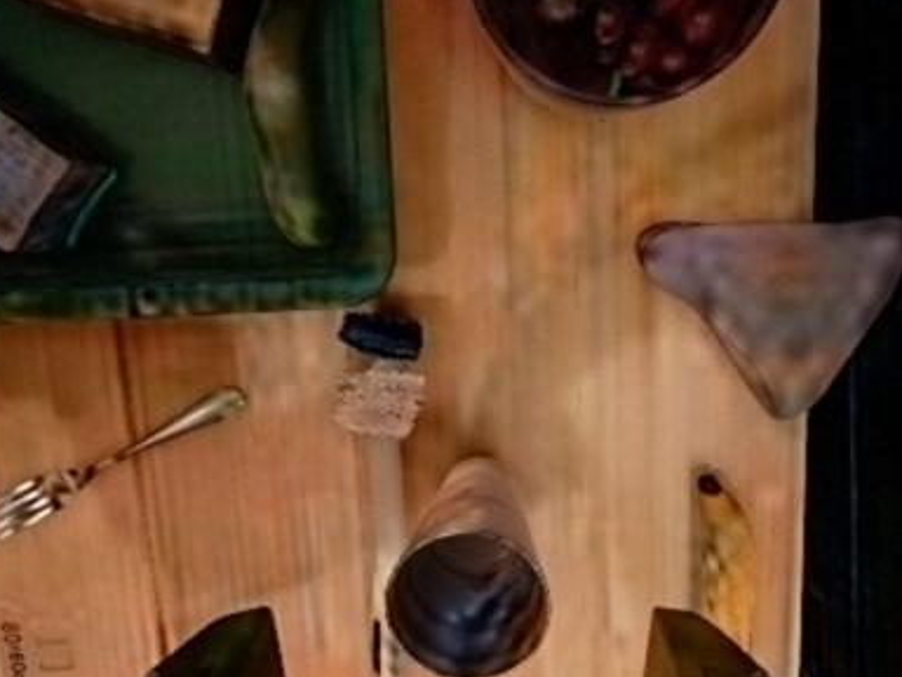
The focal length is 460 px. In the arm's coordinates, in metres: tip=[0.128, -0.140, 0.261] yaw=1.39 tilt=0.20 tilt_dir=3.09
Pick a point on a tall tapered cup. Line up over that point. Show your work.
Tall tapered cup: pixel (492, 567)
Where the gripper would land: (493, 371)
Gap right in the image ≈ 0.000 m
Gap up in the image ≈ -0.107 m
Image right, in the arm's axes = (cos(yaw), sin(yaw)) = (cos(1.39), sin(1.39)) = (0.180, 0.984)
Image up, in the arm's axes = (-sin(yaw), cos(yaw)) = (-0.984, 0.180)
Move = gap right × image right + gap up × image up = 0.000 × (0.180, 0.984) + (-0.107) × (-0.984, 0.180) = (0.105, -0.019) m
Goal = tip + move = (0.128, -0.140) + (0.105, -0.019) = (0.233, -0.159) m
Length of the move = √(0.105² + (-0.019)²) = 0.107 m
Lined up to begin with (within 0.02 m)? 0.107 ≥ 0.02, so no
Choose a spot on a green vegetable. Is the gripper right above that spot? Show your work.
Green vegetable: pixel (301, 182)
Where the gripper would land: (493, 371)
Gap right in the image ≈ -0.105 m
Gap up in the image ≈ 0.115 m
Image right, in the arm's axes = (cos(yaw), sin(yaw)) = (cos(1.39), sin(1.39)) = (0.180, 0.984)
Image up, in the arm's axes = (-sin(yaw), cos(yaw)) = (-0.984, 0.180)
Move = gap right × image right + gap up × image up = -0.105 × (0.180, 0.984) + 0.115 × (-0.984, 0.180) = (-0.132, -0.083) m
Goal = tip + move = (0.128, -0.140) + (-0.132, -0.083) = (-0.004, -0.223) m
Length of the move = √((-0.132)² + (-0.083)²) = 0.156 m
Lined up (within 0.02 m)? 0.156 ≥ 0.02, so no
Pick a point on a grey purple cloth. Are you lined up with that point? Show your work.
Grey purple cloth: pixel (828, 295)
Where the gripper would land: (493, 371)
Gap right in the image ≈ 0.205 m
Gap up in the image ≈ 0.051 m
Image right, in the arm's axes = (cos(yaw), sin(yaw)) = (cos(1.39), sin(1.39)) = (0.180, 0.984)
Image up, in the arm's axes = (-sin(yaw), cos(yaw)) = (-0.984, 0.180)
Move = gap right × image right + gap up × image up = 0.205 × (0.180, 0.984) + 0.051 × (-0.984, 0.180) = (-0.013, 0.211) m
Goal = tip + move = (0.128, -0.140) + (-0.013, 0.211) = (0.115, 0.071) m
Length of the move = √((-0.013)² + 0.211²) = 0.211 m
Lined up (within 0.02 m)? 0.211 ≥ 0.02, so no
